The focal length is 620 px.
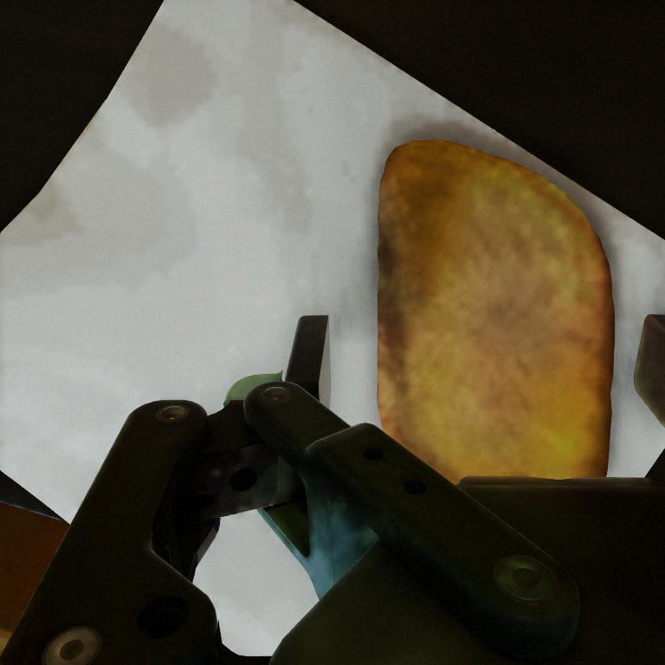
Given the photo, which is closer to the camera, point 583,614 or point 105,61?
point 583,614

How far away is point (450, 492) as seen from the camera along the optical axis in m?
0.083

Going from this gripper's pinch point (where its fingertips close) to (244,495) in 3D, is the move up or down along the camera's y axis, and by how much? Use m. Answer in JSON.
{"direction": "down", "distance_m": 0.030}

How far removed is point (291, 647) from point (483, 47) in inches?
6.27

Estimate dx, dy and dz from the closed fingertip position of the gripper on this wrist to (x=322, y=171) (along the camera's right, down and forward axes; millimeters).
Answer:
(-41, -45, 4)

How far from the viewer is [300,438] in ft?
0.335

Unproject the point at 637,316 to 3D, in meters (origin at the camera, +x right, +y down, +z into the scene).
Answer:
(0.082, -0.004, 0.167)

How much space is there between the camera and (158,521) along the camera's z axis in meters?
0.090

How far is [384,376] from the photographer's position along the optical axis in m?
0.167

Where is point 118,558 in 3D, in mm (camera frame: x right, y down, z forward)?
(-28, 29, 80)

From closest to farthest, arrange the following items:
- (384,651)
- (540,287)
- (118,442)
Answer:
1. (384,651)
2. (118,442)
3. (540,287)

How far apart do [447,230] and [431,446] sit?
0.188 ft

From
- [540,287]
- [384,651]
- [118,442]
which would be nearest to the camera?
[384,651]

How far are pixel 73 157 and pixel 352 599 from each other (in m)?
0.151

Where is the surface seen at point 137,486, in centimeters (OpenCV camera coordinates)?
(-2.9, 2.3, 9.3)

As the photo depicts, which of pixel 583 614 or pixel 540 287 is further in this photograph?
pixel 540 287

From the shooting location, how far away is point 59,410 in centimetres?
17.6

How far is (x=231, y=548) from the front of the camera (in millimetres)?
175

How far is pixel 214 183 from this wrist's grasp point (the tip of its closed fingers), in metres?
0.084

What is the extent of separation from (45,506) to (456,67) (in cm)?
17.2

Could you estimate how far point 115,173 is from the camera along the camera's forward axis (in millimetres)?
176

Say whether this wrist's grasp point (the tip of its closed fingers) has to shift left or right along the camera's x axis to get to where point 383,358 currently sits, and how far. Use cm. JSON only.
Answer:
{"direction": "left", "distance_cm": 2.5}

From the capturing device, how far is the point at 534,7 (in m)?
0.170

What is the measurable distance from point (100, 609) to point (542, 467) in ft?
0.400

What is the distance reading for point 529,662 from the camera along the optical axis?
6.8 cm

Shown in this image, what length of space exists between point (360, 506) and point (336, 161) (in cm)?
11.3
